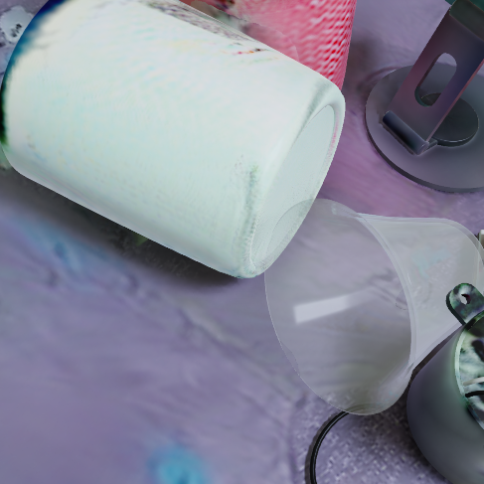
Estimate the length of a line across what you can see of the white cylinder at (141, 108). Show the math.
Actual span ≈ 12.9 cm
Edge pixels: (15, 45), (315, 195)
Span in pixels = √((315 - 15)² + (195 - 45)²) = 335 px
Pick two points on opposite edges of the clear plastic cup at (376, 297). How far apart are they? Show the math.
Actual span ≈ 7.0 cm
Edge pixels: (283, 215), (433, 348)
Span in pixels = √((433 - 283)² + (348 - 215)²) = 200 px
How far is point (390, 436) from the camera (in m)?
0.235
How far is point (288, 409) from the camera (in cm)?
23.6
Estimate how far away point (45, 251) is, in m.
0.264
